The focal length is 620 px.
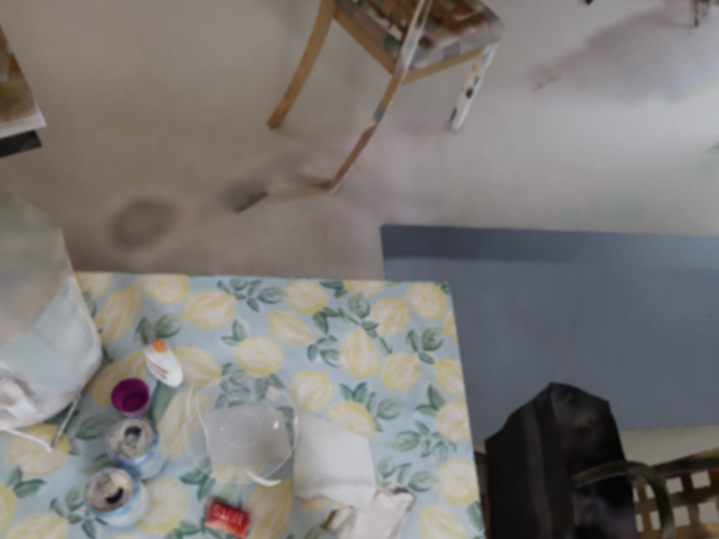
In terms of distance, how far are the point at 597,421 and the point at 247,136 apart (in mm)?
1550

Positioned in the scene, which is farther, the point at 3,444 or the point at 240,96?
the point at 240,96

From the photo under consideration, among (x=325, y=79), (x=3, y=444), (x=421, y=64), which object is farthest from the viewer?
(x=325, y=79)

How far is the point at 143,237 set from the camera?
1.926 m

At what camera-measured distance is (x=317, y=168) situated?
2.161m

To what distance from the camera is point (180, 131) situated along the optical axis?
2129mm

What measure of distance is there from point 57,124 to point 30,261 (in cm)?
153.5

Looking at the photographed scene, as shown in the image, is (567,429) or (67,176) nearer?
(567,429)

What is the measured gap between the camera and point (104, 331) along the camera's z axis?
1.004 metres

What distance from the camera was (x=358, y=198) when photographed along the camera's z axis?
7.006 ft

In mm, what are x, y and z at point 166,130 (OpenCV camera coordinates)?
(-635, -458, 2121)

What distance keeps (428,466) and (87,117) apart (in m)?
1.683

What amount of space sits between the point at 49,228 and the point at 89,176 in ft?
4.467

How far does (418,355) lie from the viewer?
1.080 metres

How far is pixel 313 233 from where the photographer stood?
2.040 metres

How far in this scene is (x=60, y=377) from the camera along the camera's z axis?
868 mm

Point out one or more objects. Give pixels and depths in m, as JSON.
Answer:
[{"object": "crumpled wrapper", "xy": [360, 528], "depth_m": 0.926}, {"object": "black tote bag", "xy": [572, 449], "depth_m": 1.001}, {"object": "purple cup", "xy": [126, 399], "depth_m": 0.958}, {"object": "blue soda can", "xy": [123, 501], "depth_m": 0.786}, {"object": "chair", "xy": [410, 33], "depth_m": 1.710}, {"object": "clear plastic packaging", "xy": [231, 448], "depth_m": 0.949}]

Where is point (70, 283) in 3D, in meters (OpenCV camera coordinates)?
(-0.336, 0.017, 0.746)
